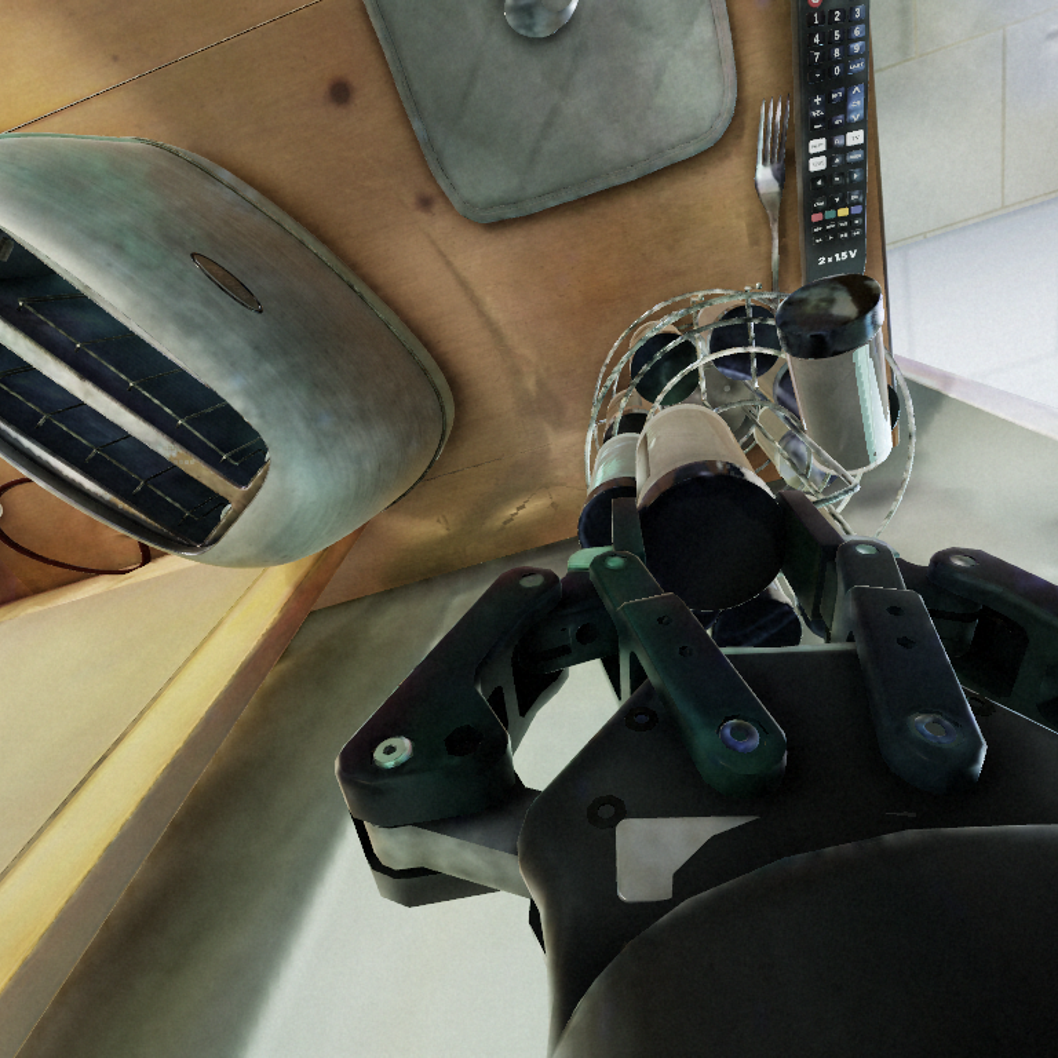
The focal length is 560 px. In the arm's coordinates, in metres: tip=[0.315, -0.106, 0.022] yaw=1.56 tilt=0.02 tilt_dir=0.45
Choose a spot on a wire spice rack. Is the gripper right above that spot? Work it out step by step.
Wire spice rack: pixel (714, 390)
Where the gripper would land: (674, 443)
Offset right in the image ~ 0.061 m
Offset up in the image ~ -0.032 m, ignoring height (the point only appears above the landing spot because of the viewpoint)
Image right, in the arm's axes = (cos(yaw), sin(yaw)) = (cos(1.56), sin(1.56)) = (0.011, 1.000)
Image up, in the arm's axes = (-sin(yaw), cos(yaw)) = (-1.000, 0.011)
Move = offset right * image right + offset up * image up = 0.061 * (0.011, 1.000) + (-0.032) * (-1.000, 0.011) = (0.033, 0.061) m
Target = tip + move = (0.315, -0.106) + (0.033, 0.061) = (0.348, -0.045) m
Length of the move = sqrt(0.033**2 + 0.061**2) = 0.069 m
Lined up (within 0.02 m)? 0.069 >= 0.02, so no
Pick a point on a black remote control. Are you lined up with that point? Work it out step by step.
Black remote control: pixel (846, 35)
Where the gripper would land: (674, 443)
Offset right in the image ~ 0.128 m
Offset up in the image ~ 0.185 m
Image right, in the arm's axes = (cos(yaw), sin(yaw)) = (cos(1.56), sin(1.56)) = (0.011, 1.000)
Image up, in the arm's axes = (-sin(yaw), cos(yaw)) = (-1.000, 0.011)
Move = offset right * image right + offset up * image up = 0.128 * (0.011, 1.000) + 0.185 * (-1.000, 0.011) = (-0.184, 0.130) m
Target = tip + move = (0.315, -0.106) + (-0.184, 0.130) = (0.131, 0.024) m
Length of the move = sqrt((-0.184)**2 + 0.130**2) = 0.225 m
Lined up (within 0.02 m)? 0.225 >= 0.02, so no
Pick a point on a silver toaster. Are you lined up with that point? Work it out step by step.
Silver toaster: pixel (95, 328)
Where the gripper would land: (674, 443)
Offset right in the image ~ -0.304 m
Offset up in the image ~ 0.046 m
Image right, in the arm's axes = (cos(yaw), sin(yaw)) = (cos(1.56), sin(1.56)) = (0.011, 1.000)
Image up, in the arm's axes = (-sin(yaw), cos(yaw)) = (-1.000, 0.011)
Move = offset right * image right + offset up * image up = -0.304 * (0.011, 1.000) + 0.046 * (-1.000, 0.011) = (-0.049, -0.303) m
Target = tip + move = (0.315, -0.106) + (-0.049, -0.303) = (0.266, -0.409) m
Length of the move = sqrt((-0.049)**2 + (-0.303)**2) = 0.307 m
Lined up (within 0.02 m)? 0.307 >= 0.02, so no
